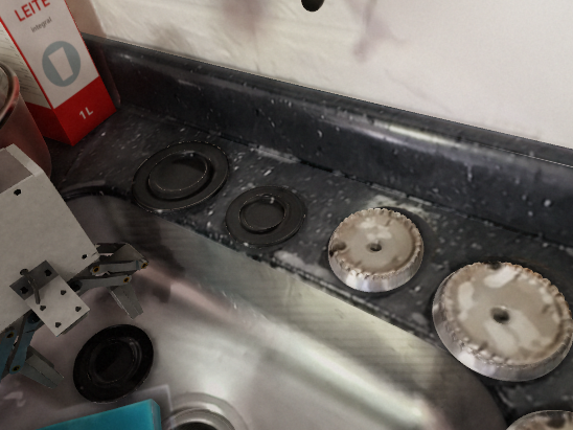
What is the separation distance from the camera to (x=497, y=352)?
270 millimetres

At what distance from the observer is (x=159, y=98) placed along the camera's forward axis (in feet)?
1.572

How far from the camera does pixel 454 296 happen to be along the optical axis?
0.297m

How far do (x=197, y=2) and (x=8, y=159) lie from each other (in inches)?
8.12

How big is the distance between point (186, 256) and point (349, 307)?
0.578 feet

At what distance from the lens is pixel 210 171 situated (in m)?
0.415

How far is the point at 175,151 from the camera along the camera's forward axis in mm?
445

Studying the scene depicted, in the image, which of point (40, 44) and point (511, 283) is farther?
point (40, 44)

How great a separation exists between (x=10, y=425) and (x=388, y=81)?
0.456 meters

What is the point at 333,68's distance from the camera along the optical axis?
35.4 centimetres

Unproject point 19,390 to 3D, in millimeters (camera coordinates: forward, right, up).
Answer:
(433, -265, -174)

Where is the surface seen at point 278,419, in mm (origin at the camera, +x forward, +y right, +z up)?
(393, -7, -183)

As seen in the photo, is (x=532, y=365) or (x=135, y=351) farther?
(x=135, y=351)

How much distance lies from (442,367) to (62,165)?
1.322ft

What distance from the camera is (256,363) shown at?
0.424 meters

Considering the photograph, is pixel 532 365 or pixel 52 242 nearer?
pixel 532 365

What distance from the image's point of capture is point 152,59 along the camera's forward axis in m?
0.450

